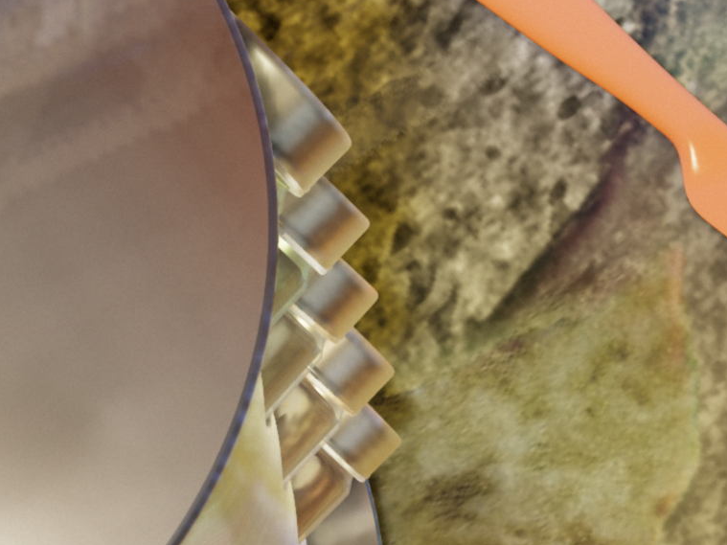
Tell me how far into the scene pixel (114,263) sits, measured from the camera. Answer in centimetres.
Roughly 63.6cm.
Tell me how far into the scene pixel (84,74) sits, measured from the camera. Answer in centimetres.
Roughly 64.5cm.
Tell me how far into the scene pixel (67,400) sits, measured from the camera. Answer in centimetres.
Roughly 63.0cm.
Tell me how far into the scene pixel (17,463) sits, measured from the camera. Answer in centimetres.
Roughly 62.8cm.
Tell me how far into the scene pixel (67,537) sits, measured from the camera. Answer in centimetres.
Roughly 62.7cm.
